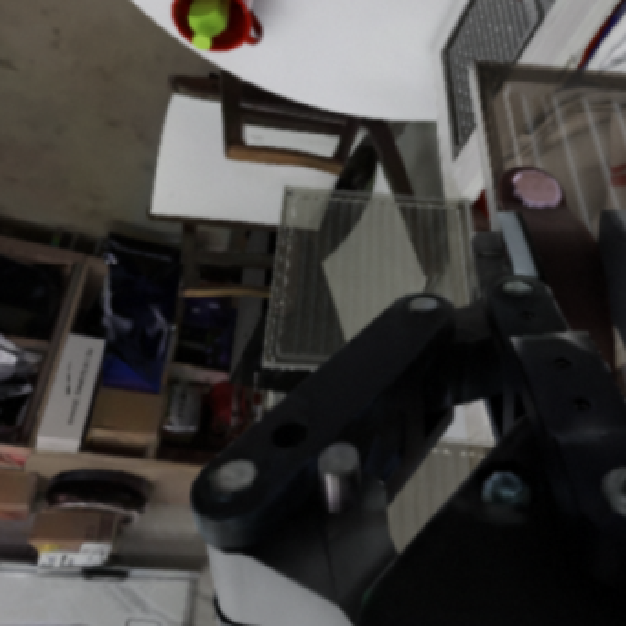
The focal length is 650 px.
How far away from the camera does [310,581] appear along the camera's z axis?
0.081 meters

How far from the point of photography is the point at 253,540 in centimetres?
8.4

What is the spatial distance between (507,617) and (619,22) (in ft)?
1.764

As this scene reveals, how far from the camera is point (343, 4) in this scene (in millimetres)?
821

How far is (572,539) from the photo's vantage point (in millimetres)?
71

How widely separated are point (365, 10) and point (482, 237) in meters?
0.775

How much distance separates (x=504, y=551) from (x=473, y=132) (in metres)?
0.651

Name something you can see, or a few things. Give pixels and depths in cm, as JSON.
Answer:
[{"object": "green bottle", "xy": [211, 22], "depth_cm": 75.5}]

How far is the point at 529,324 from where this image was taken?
0.356ft

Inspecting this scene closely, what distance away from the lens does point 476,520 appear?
77mm

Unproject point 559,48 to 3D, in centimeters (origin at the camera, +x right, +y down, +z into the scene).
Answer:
(20.9, -22.5, 51.2)

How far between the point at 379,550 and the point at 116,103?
2.061 m

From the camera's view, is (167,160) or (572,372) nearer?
(572,372)

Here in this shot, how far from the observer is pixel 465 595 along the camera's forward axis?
0.070 metres

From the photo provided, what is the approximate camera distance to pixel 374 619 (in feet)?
0.229

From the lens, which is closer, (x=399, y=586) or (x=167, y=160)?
(x=399, y=586)

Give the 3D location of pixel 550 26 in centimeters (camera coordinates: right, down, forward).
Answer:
(21.0, -25.4, 53.3)
